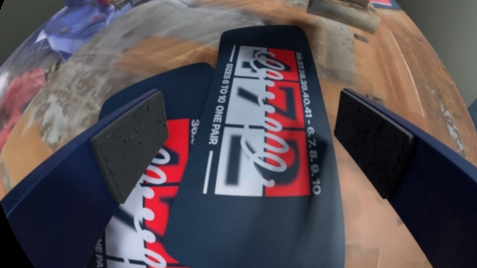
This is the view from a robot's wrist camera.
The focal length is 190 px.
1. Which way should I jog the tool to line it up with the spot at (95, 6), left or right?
Left, as far as I can tell.
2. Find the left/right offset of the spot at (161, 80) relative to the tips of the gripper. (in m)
0.064 m to the left, roughly.
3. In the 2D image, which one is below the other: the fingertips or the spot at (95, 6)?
The fingertips appear below the spot at (95, 6) in the 2D image.
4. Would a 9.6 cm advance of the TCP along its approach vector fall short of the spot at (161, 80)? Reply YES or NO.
NO
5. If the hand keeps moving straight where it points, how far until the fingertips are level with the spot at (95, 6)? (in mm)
The spot at (95, 6): 253 mm.
